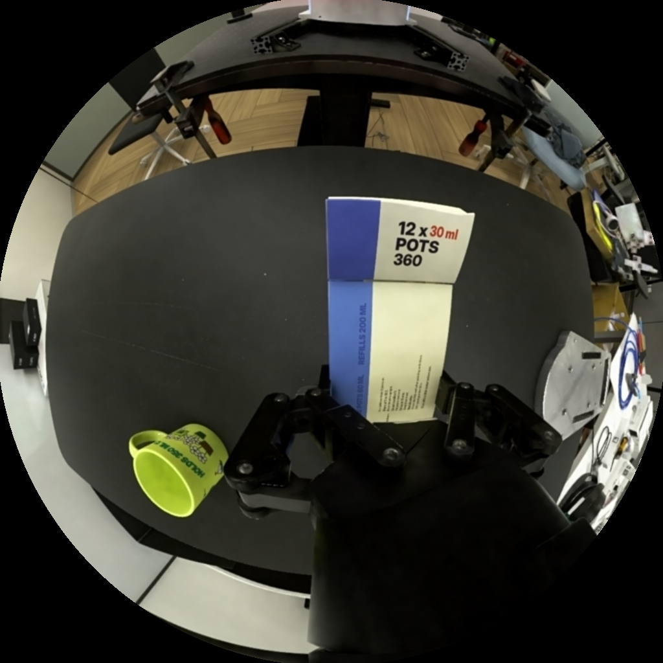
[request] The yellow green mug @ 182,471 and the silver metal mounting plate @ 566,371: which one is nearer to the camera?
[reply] the yellow green mug
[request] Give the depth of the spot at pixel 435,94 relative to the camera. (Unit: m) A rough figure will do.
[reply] about 0.20 m
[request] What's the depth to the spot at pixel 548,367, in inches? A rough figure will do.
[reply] about 9 in
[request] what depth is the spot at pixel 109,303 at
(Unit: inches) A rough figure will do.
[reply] about 10 in
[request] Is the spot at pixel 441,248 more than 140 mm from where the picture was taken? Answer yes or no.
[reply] no
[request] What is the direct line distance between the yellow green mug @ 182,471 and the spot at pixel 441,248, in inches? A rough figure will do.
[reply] about 11 in
